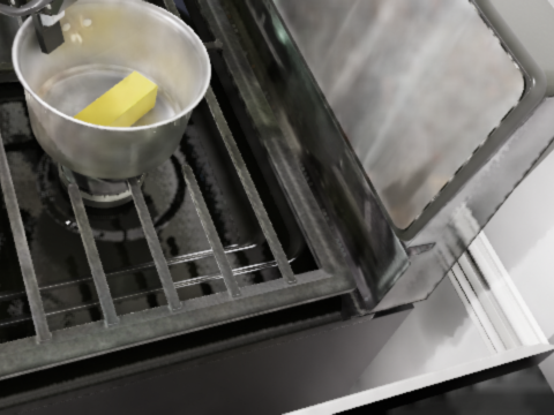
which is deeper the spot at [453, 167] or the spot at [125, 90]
The spot at [125, 90].

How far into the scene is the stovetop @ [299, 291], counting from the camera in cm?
About 63.0 cm.

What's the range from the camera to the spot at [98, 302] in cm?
About 62.6 cm.

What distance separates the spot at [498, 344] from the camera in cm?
About 70.9 cm.

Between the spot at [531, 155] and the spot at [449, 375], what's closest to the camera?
The spot at [531, 155].

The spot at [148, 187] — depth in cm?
About 72.6 cm.

